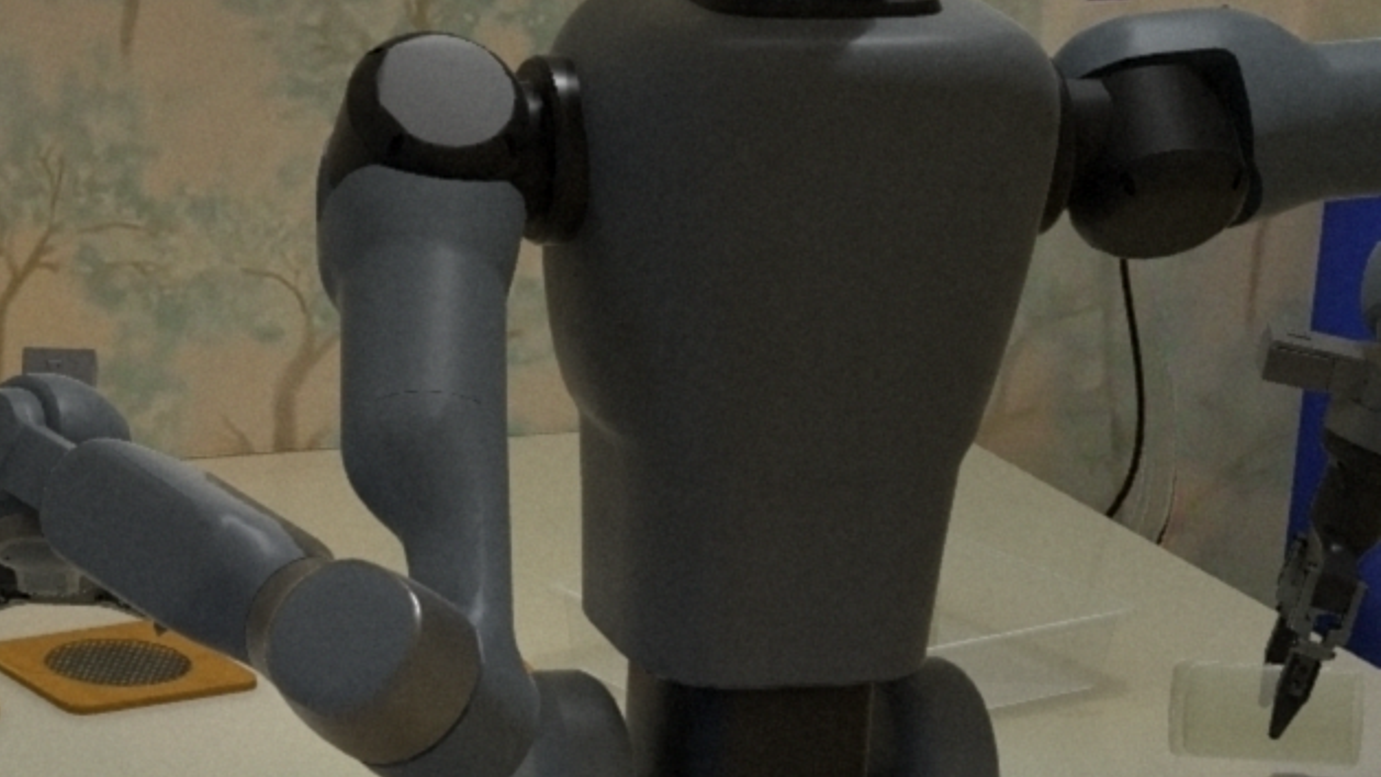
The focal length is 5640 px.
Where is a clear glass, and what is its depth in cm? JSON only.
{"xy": [1215, 710], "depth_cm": 359.9}
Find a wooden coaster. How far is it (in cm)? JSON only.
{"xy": [154, 677], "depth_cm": 377.9}
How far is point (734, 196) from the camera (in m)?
2.992
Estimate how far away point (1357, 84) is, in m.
3.129
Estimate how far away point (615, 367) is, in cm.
306.0
